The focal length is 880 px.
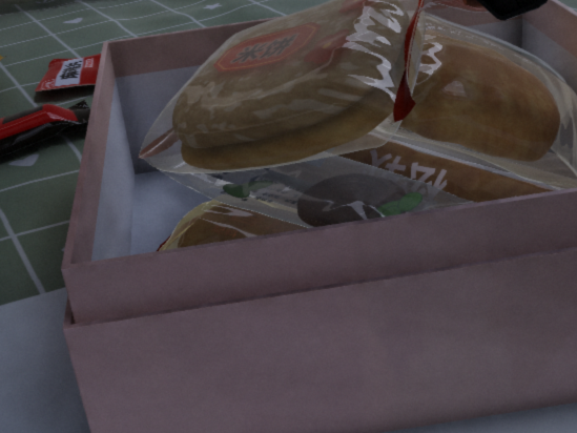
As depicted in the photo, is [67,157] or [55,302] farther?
[67,157]

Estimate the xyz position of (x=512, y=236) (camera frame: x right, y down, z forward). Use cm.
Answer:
(5.6, 0.5, 22.4)

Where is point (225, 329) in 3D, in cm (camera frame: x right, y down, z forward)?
(-1.6, 2.9, 22.2)

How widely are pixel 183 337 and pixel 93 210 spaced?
6.1 cm

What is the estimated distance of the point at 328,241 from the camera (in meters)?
0.218

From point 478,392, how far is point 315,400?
1.78 inches

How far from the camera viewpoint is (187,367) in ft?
0.743

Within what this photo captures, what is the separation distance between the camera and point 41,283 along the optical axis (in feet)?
1.106

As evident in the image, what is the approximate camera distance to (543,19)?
0.373m

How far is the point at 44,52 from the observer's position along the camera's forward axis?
604 mm

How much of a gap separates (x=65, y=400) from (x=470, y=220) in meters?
0.138

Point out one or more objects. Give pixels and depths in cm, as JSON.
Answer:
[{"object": "red snack sachet", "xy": [74, 75], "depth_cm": 53.4}, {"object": "round rice cracker packet", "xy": [259, 91], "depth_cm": 28.0}, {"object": "chocolate bar", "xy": [33, 127], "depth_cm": 44.7}]

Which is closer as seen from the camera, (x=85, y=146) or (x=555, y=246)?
(x=555, y=246)

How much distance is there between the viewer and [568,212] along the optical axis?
8.77 inches

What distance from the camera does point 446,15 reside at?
15.41 inches

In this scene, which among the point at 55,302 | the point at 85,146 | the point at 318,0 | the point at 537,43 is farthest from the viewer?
the point at 318,0

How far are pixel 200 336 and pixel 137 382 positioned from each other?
2.1cm

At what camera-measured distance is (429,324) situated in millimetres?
230
